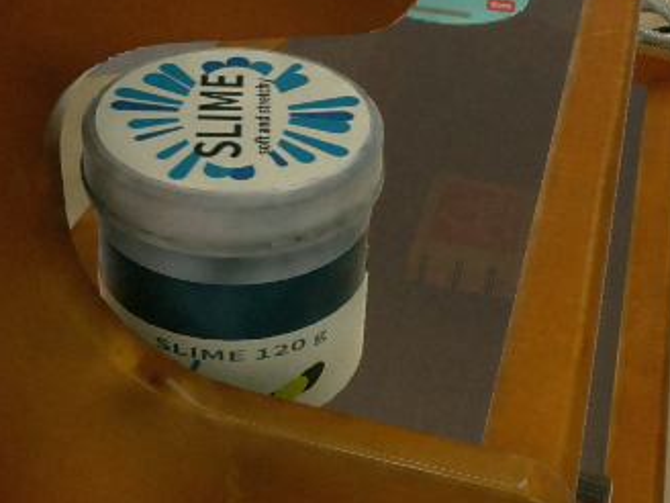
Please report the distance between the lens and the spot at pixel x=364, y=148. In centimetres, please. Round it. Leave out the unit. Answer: 25
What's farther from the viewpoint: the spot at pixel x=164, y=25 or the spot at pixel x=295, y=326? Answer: spot at pixel x=295, y=326
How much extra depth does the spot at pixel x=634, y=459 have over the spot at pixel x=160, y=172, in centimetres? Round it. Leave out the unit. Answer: 22
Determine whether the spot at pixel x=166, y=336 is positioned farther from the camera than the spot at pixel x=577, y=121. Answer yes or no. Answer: no
